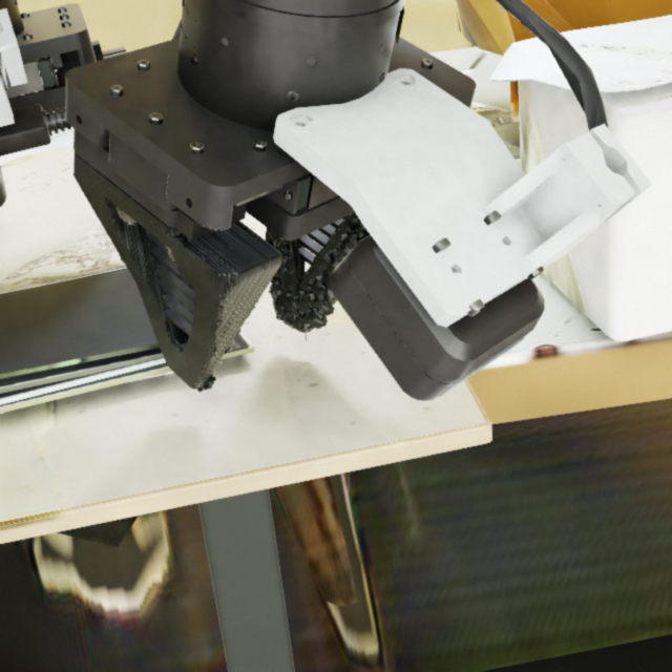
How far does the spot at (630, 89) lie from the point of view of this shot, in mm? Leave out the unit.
391
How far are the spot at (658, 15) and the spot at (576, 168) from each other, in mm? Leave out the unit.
305
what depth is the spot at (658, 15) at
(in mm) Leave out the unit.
548
